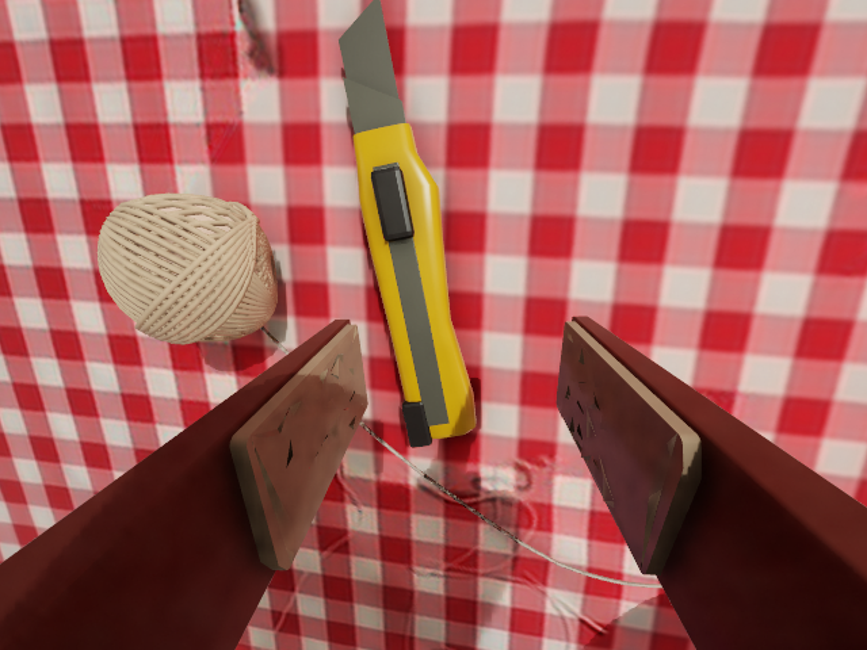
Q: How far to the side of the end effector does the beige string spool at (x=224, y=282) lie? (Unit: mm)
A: 76mm left
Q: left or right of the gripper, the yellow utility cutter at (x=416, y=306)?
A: left
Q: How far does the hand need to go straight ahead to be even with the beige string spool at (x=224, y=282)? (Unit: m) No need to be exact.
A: 0.03m
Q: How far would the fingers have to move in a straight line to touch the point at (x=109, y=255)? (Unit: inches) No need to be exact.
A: 4in
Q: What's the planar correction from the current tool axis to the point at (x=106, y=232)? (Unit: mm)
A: 104mm left, then 29mm up
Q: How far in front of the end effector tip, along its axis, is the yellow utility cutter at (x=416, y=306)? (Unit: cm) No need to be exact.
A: 5cm
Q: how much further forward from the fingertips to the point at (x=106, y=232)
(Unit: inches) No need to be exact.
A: 1in
